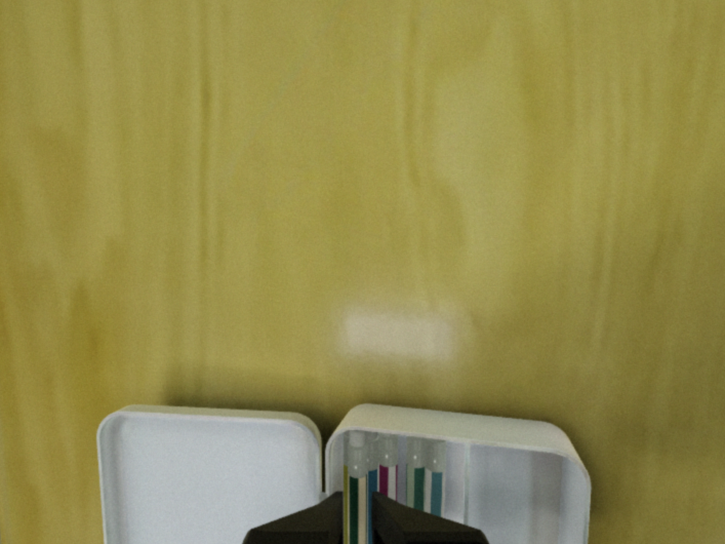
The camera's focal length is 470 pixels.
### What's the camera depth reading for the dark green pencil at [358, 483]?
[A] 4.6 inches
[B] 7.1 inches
B

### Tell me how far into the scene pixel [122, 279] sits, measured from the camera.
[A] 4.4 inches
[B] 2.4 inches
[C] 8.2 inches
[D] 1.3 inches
C

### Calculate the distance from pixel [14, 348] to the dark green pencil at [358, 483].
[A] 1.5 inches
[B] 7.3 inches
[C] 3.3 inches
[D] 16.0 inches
B

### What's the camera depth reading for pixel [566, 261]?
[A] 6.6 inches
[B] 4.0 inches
A

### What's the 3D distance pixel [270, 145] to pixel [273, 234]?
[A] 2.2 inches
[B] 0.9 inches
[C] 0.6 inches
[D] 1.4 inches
D

